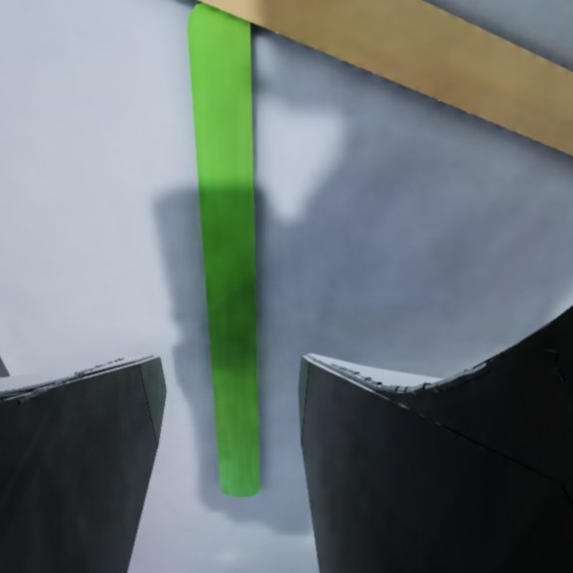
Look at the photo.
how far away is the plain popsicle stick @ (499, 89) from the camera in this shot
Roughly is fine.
~3 inches

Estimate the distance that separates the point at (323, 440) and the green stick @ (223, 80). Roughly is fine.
~2 inches

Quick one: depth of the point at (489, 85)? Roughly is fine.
~3 inches

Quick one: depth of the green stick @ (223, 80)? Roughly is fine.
~3 inches

